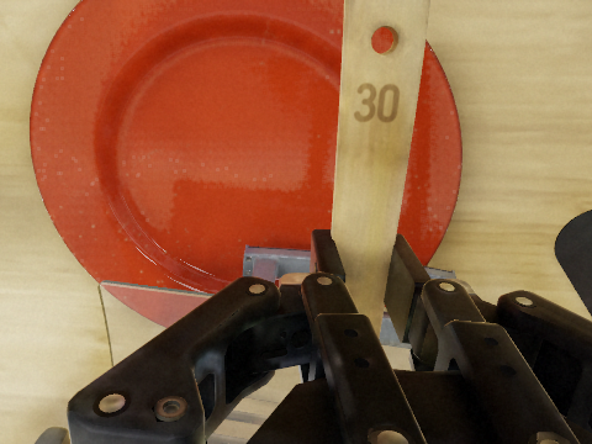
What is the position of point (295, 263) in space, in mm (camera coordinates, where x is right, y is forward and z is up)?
(-1, 286, -26)

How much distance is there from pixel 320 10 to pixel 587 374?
0.648 ft

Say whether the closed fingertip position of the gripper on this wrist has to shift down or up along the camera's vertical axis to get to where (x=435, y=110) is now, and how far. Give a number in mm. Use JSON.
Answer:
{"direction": "up", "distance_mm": 74}

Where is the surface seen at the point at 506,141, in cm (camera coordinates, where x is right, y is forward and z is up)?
(12.5, 28.3, 4.8)

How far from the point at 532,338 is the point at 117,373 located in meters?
0.099

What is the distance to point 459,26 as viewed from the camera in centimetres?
25.3

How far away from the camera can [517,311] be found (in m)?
0.119

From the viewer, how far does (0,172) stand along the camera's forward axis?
0.995 feet

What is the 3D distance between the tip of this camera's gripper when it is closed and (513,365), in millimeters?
85

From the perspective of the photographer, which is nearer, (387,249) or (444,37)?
(387,249)

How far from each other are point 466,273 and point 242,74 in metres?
0.203

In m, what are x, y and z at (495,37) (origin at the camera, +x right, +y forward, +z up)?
(0.107, 0.256, 0.100)

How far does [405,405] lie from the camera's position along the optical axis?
7.9 cm

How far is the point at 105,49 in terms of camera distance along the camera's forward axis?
0.246 metres

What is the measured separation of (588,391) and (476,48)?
8.02 inches

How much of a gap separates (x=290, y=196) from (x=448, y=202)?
0.097m

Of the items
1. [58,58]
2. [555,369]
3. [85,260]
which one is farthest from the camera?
[85,260]

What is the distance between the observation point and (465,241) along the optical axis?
316 mm

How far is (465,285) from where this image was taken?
0.140m

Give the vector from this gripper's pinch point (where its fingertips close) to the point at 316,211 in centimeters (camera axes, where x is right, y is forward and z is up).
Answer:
(-0.8, 13.5, 2.0)

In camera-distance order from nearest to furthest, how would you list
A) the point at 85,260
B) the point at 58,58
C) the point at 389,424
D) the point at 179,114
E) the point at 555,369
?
1. the point at 389,424
2. the point at 555,369
3. the point at 58,58
4. the point at 179,114
5. the point at 85,260

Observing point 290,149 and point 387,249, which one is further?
point 290,149

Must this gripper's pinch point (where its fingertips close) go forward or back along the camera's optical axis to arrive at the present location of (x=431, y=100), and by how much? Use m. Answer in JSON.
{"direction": "forward", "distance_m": 0.079}

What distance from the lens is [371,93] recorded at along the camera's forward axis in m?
0.140

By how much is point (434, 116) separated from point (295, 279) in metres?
0.158

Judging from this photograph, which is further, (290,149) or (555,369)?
(290,149)

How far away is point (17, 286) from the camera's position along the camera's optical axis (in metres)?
0.350
